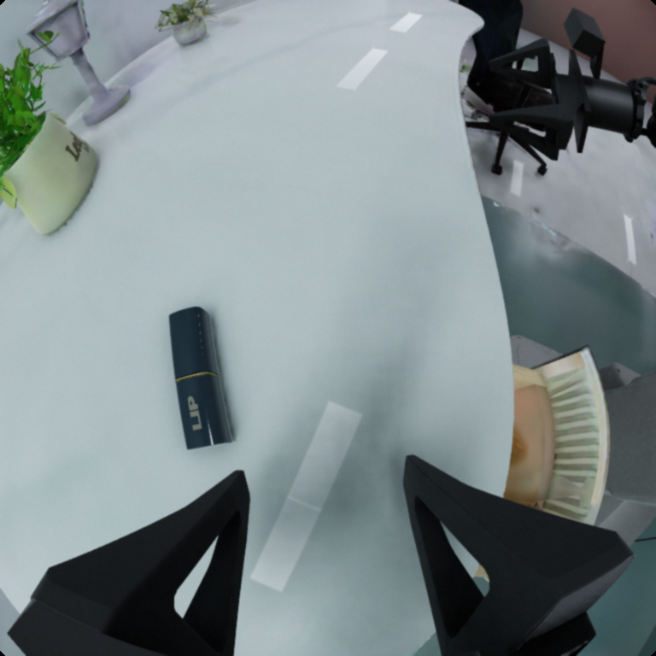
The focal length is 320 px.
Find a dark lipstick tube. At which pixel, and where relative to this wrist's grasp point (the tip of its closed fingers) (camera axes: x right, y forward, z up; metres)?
[197,384], offset (-0.062, 0.041, 0.025)

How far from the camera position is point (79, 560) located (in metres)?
0.034

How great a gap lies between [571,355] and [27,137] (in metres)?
0.537

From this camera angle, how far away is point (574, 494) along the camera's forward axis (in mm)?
210

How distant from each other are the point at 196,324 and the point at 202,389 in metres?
0.035

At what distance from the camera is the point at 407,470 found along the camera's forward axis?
0.317ft

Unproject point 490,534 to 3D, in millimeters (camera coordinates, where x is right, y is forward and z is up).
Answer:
(30, 44, -37)

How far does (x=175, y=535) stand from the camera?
5.2 cm

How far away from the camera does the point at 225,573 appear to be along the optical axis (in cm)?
7.1

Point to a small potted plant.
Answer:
[184, 23]

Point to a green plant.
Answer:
(43, 184)

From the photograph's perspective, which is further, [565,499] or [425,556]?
[565,499]

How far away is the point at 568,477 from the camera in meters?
0.229

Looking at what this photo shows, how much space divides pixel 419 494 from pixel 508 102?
1.909 m

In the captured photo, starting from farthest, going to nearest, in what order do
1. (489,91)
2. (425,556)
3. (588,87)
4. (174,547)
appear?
(489,91)
(588,87)
(425,556)
(174,547)

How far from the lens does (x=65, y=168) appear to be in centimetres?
18.9

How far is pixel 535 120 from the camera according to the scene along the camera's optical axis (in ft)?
0.660

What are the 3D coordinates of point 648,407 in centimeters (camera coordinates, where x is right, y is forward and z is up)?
(44.2, 26.6, -10.9)

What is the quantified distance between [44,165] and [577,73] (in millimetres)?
492

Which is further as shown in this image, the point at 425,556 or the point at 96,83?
the point at 96,83
